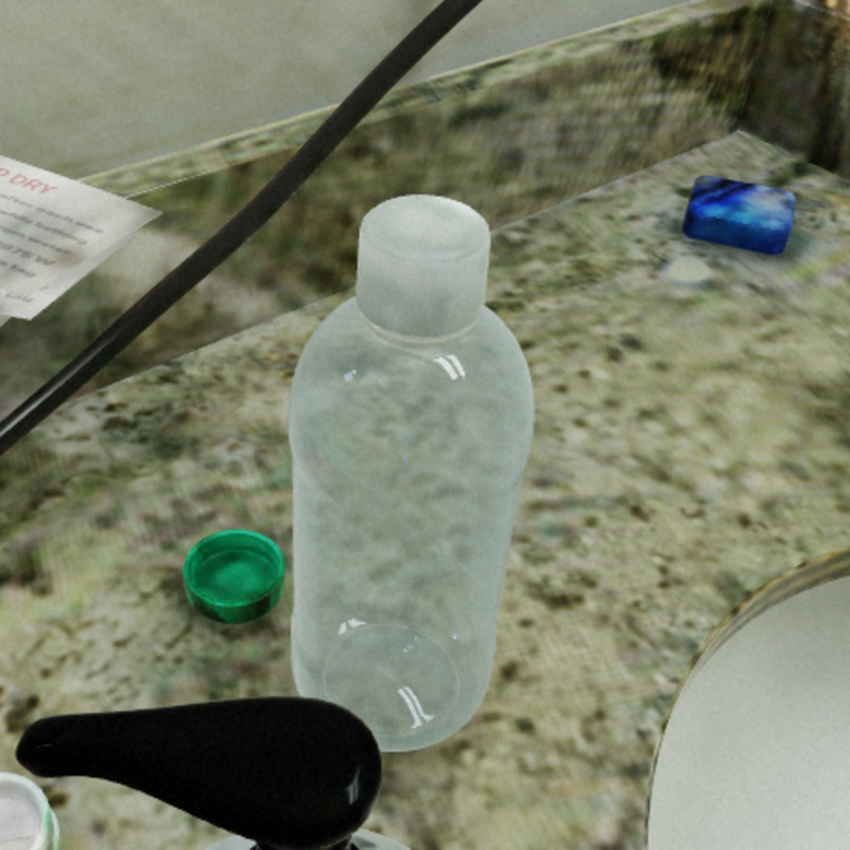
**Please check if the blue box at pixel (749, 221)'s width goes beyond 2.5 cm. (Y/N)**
Y

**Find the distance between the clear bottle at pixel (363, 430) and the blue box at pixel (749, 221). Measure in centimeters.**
35.4 cm

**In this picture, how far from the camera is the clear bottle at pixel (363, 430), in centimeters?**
24.1 cm

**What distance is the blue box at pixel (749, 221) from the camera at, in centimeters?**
52.6 cm

